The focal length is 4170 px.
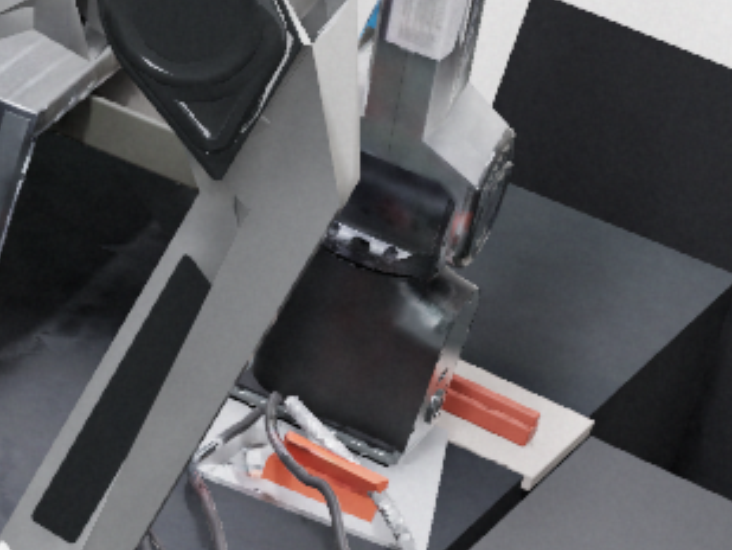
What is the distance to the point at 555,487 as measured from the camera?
6.825 feet

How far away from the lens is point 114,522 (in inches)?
57.12

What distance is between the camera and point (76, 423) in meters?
1.440

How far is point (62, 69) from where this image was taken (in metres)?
1.921

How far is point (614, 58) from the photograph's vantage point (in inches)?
94.76

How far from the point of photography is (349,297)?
6.547 feet

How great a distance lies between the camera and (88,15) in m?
1.378

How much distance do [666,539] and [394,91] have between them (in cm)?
29.0

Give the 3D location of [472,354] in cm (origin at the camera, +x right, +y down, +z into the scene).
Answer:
(5.6, 4.2, 218.7)

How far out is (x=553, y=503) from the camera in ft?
6.762

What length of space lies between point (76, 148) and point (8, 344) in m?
0.284

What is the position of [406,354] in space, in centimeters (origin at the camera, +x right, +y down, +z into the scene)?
(1.9, 3.8, 200.1)

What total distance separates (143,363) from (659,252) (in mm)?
1023

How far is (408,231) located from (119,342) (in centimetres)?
57.2

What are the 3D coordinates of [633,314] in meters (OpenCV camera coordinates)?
(0.148, 0.022, 2.316)

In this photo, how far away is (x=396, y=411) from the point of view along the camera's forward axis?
201.1 cm
